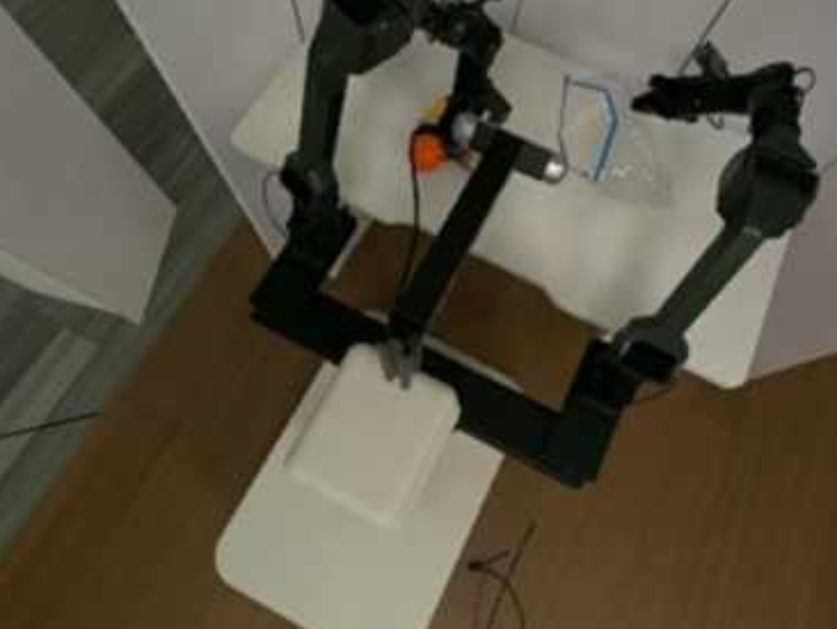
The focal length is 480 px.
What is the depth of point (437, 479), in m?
1.051
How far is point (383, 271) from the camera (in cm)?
177.3
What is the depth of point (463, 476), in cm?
105.6
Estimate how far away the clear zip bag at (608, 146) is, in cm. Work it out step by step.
True span: about 27.6 cm
Edge pixels: (587, 78), (628, 207)
Apparent span = sqrt((628 - 587)^2 + (207 - 78)^2) = 135 px
Distance = focal length * true span / apparent span = 480 * 27.6 / 135 = 98.1 cm
